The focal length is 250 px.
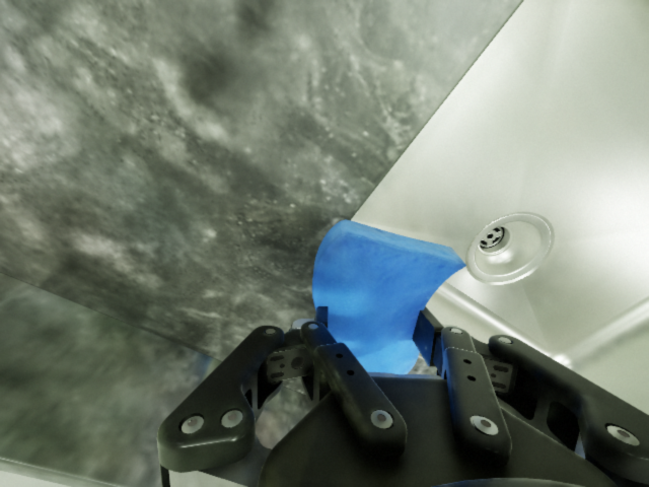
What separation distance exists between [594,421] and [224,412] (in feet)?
0.338

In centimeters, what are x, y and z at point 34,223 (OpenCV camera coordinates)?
(-20.9, -1.4, 18.3)

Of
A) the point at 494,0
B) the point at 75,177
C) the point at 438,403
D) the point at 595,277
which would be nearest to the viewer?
the point at 438,403

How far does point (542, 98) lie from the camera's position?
0.271 m

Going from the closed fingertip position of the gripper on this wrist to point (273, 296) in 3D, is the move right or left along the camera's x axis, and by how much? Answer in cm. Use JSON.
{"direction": "left", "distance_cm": 7.1}

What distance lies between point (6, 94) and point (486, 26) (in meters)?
0.266

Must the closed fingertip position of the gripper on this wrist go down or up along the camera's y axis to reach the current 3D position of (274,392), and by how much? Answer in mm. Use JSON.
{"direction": "down", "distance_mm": 20}

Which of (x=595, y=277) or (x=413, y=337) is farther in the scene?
(x=595, y=277)

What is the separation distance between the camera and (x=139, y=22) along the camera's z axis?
0.130 metres

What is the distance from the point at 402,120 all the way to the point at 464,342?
0.404 feet

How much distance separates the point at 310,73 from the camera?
0.140 m

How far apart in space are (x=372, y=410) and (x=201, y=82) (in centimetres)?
17.3

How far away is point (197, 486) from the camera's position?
0.063 m

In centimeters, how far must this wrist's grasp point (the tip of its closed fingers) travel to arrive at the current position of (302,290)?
6.4

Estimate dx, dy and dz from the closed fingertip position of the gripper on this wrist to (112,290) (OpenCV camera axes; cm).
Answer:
(-20.5, -0.4, 4.5)

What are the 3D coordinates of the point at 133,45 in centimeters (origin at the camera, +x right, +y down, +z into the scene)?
(-10.1, -10.4, 13.4)

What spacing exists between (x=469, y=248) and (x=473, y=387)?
33.4cm

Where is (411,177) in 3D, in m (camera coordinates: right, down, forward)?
(0.105, -0.081, 0.309)

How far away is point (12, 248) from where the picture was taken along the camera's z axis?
7.60 inches

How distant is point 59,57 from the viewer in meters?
0.137

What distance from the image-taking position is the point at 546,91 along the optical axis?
26.8 centimetres

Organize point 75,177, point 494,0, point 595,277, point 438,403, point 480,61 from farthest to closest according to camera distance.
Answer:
point 595,277
point 480,61
point 75,177
point 494,0
point 438,403

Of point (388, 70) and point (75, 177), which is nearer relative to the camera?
point (388, 70)

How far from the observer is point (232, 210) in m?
0.178

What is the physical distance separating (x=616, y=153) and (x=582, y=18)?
156 millimetres

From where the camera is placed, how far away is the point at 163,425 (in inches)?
2.57

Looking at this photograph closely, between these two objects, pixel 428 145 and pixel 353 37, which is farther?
pixel 428 145
